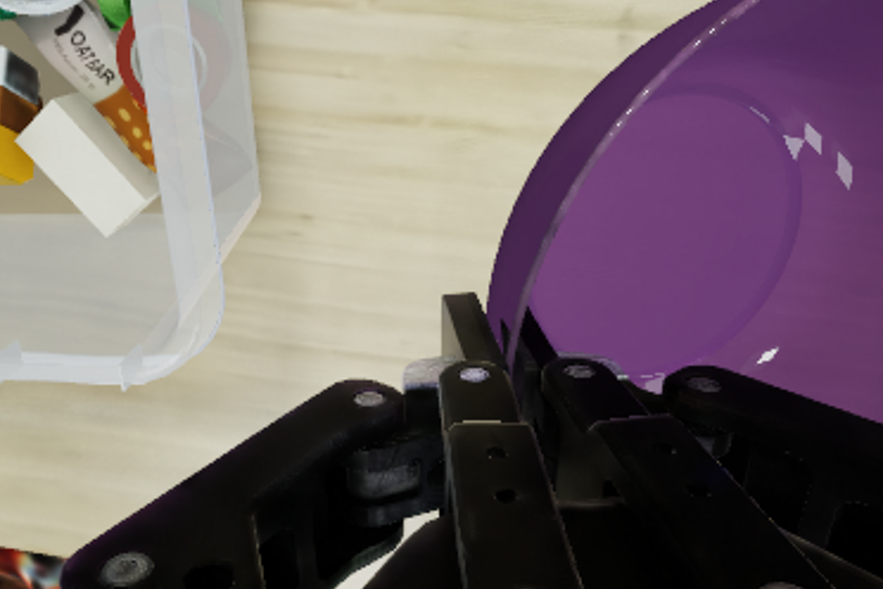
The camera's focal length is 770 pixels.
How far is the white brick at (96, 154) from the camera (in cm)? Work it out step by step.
Physical size ≈ 4.1 cm
Endpoints: (60, 189), (117, 135)
Size in the image = sqrt((117 - 60)^2 + (189 - 135)^2) = 79 px
Distance from the camera = focal length * physical size / size in the image = 770 * 4.1 / 79 = 40.0 cm
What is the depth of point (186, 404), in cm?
48.3
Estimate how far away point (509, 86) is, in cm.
37.5
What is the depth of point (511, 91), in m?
0.376
